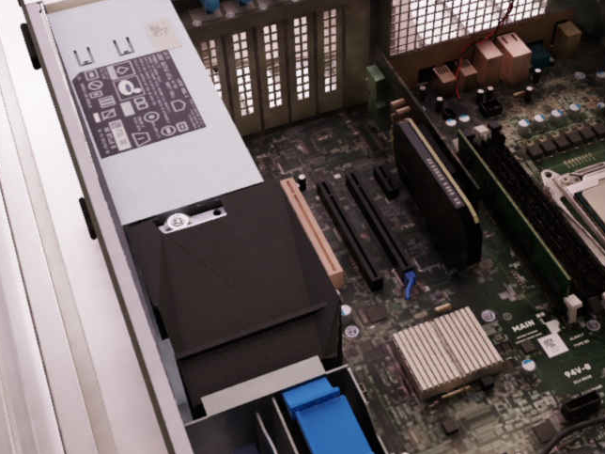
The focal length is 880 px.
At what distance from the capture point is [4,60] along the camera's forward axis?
0.74 meters

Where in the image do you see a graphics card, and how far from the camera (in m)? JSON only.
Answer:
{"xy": [451, 209], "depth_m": 0.488}

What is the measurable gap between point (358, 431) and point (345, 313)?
20.3 cm

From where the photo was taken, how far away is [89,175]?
15.34 inches

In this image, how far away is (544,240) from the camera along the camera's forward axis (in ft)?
1.80

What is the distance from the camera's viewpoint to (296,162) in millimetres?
606

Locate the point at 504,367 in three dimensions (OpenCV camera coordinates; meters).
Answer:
(0.114, 0.079, 0.492)

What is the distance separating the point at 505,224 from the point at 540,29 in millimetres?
183

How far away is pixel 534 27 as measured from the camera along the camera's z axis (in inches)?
25.48

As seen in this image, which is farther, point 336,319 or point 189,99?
point 189,99

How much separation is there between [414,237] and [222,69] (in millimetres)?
162

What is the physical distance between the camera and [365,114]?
24.96 inches

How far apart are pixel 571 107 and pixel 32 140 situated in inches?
15.50

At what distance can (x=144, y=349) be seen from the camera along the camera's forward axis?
33.0 centimetres

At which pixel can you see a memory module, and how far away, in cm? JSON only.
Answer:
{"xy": [480, 171], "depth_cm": 55.9}

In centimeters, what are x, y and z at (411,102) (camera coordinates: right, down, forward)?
(6.7, -7.6, 54.0)

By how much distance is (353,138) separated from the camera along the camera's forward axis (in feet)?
2.03

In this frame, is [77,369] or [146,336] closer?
[146,336]

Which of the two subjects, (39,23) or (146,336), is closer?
(146,336)
